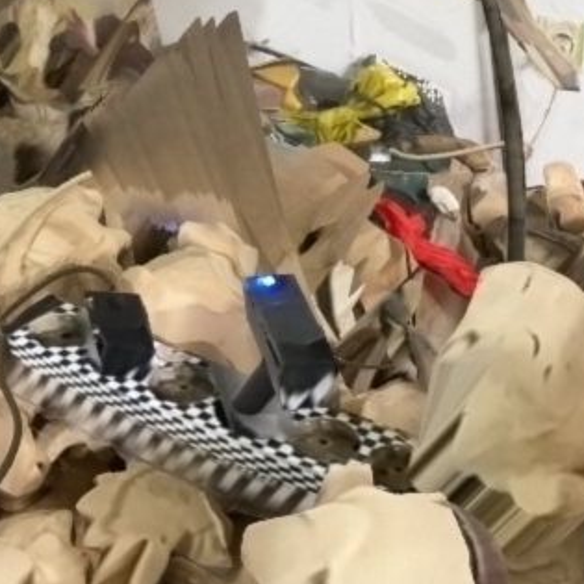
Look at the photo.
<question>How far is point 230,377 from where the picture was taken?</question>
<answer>42.2 centimeters</answer>
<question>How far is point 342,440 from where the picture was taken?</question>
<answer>38.4 centimeters</answer>
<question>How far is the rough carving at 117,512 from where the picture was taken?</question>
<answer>36.0 centimeters</answer>
